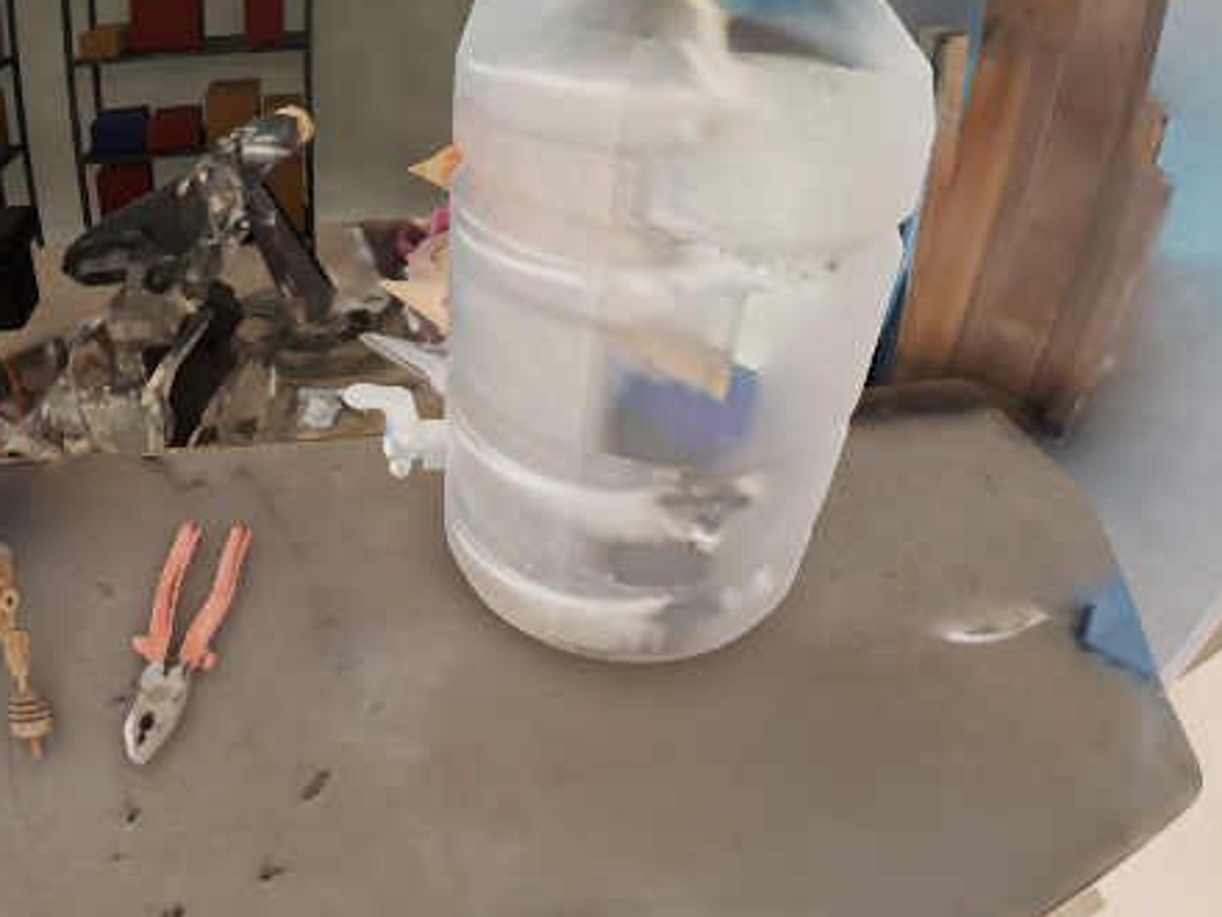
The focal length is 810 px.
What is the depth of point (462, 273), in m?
0.433
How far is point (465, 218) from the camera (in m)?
0.415
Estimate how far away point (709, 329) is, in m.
0.367
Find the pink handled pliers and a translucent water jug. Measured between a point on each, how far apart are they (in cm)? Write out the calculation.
Pink handled pliers: pixel (159, 698), depth ≈ 43.5 cm
Translucent water jug: pixel (731, 212), depth ≈ 33.6 cm
Gap in the image plane ≈ 42.7 cm
Depth gap = 43.5 - 33.6 = 9.9 cm
Straight-line distance = sqrt(gap in the image plane^2 + depth gap^2) = sqrt(42.7^2 + 9.9^2) = 43.8 cm
